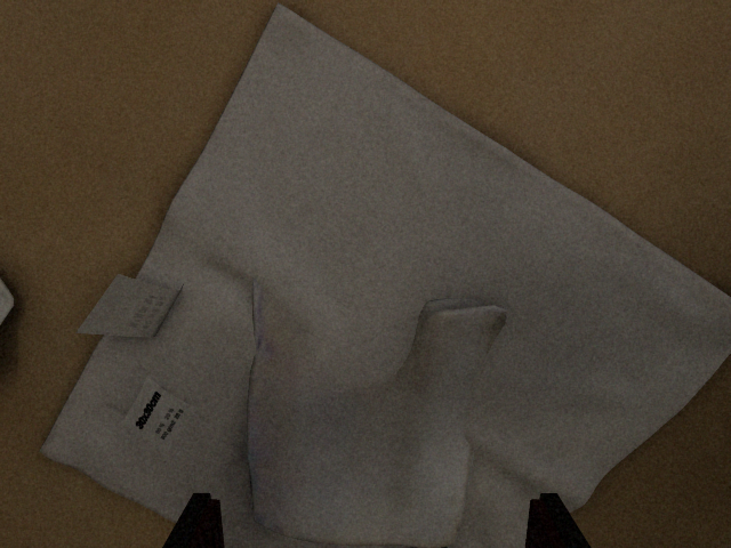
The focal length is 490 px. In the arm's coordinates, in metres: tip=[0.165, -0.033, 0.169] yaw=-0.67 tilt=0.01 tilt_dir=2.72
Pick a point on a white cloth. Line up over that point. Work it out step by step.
White cloth: at (300, 433)
Spot straight below the gripper: (373, 325)
Gap right in the picture ~ -0.041 m
Gap up in the picture ~ -0.064 m
Picture right, in the arm's axes = (cos(yaw), sin(yaw)) = (cos(-0.67), sin(-0.67)) = (0.784, -0.621)
Picture up, in the arm's axes = (-sin(yaw), cos(yaw)) = (0.621, 0.784)
Move = gap right * picture right + gap up * picture up = -0.041 * (0.784, -0.621) + (-0.064) * (0.621, 0.784) = (-0.072, -0.025) m
New position = tip + move = (0.165, -0.033) + (-0.072, -0.025) = (0.093, -0.058) m
Length of the move = sqrt((-0.072)**2 + (-0.025)**2) = 0.076 m
Already lined up (within 0.02 m)? 0.076 >= 0.02, so no
